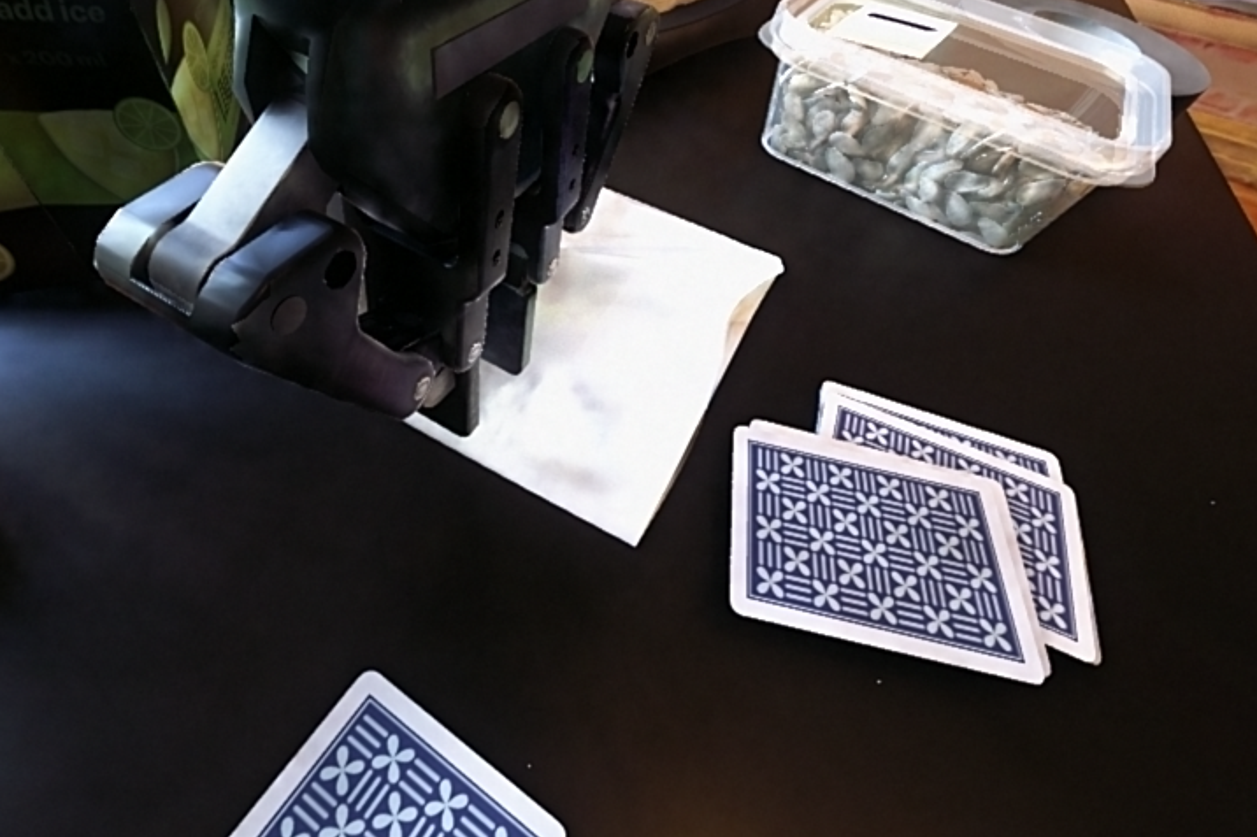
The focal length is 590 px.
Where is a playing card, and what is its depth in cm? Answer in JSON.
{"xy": [1040, 543], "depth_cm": 19.4}
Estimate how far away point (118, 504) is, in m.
0.17
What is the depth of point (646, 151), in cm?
32.6
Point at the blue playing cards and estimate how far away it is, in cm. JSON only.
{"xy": [792, 532], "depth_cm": 18.1}
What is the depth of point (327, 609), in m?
0.16
